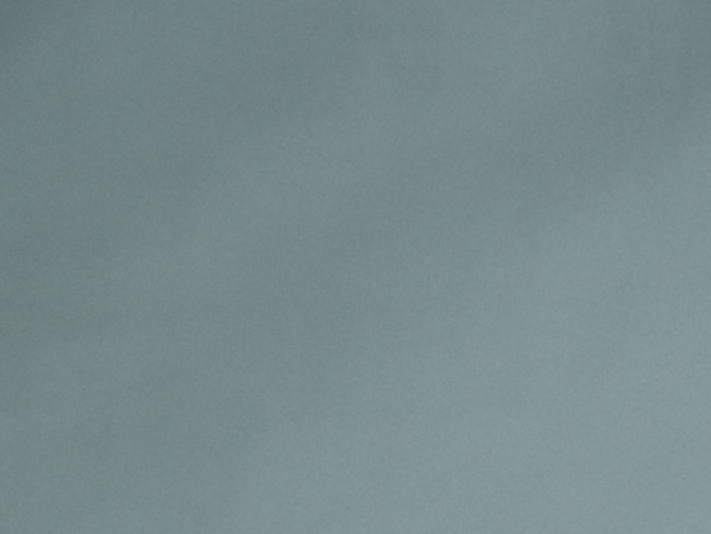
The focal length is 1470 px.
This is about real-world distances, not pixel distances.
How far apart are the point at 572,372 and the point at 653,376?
0.014m

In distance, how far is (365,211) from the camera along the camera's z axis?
23.8cm

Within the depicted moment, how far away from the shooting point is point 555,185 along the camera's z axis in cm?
23.4

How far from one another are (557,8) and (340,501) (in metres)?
0.092

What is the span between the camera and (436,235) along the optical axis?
23.8 cm

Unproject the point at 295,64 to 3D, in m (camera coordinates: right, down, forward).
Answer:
(-0.009, -0.032, 0.230)

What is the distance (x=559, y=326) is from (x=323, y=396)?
41mm

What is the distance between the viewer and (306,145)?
0.234 meters

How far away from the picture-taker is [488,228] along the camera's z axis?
0.237 metres

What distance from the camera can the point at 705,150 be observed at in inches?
9.10

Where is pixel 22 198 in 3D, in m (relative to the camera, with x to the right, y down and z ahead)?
(-0.054, -0.011, 0.240)

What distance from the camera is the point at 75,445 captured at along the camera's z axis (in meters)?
0.255

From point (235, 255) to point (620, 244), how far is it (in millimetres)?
63

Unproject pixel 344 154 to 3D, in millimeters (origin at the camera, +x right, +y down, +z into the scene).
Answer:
(-2, -18, 234)

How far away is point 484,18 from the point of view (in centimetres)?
22.6

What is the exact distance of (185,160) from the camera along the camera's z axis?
23.6 cm

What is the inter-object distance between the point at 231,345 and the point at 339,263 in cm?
2.3
